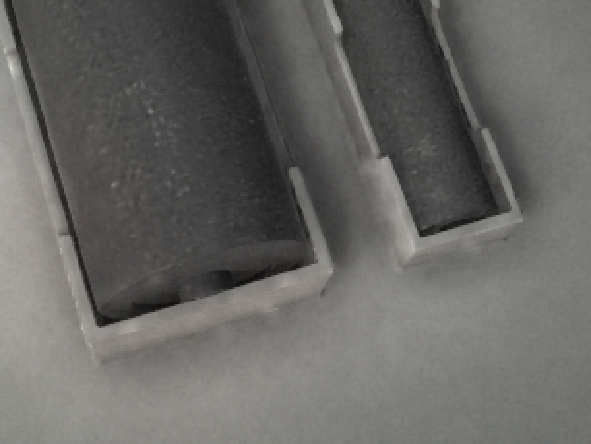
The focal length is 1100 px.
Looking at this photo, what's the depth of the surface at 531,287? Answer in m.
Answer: 0.187
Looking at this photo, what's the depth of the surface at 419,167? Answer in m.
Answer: 0.177
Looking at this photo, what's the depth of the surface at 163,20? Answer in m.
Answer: 0.160
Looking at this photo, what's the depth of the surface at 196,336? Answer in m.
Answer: 0.181
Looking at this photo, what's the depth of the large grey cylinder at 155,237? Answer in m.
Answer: 0.152
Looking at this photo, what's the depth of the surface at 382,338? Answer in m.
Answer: 0.183
